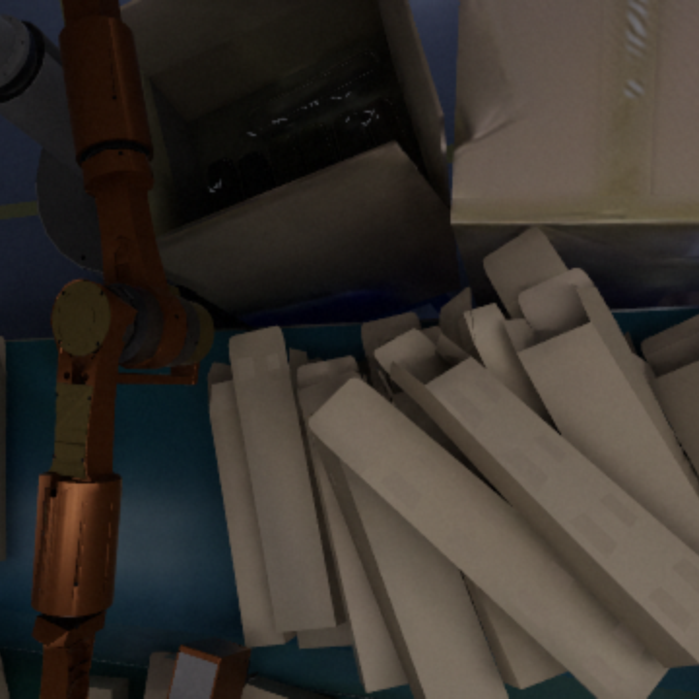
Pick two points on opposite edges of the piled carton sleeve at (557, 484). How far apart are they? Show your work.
Actual span ~ 6.8 cm
Edges: (526, 521), (582, 456)
Span in the image = sqrt((582 - 526)**2 + (521 - 456)**2) = 86 px
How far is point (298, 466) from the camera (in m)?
0.691
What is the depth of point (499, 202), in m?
0.670
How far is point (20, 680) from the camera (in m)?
0.863
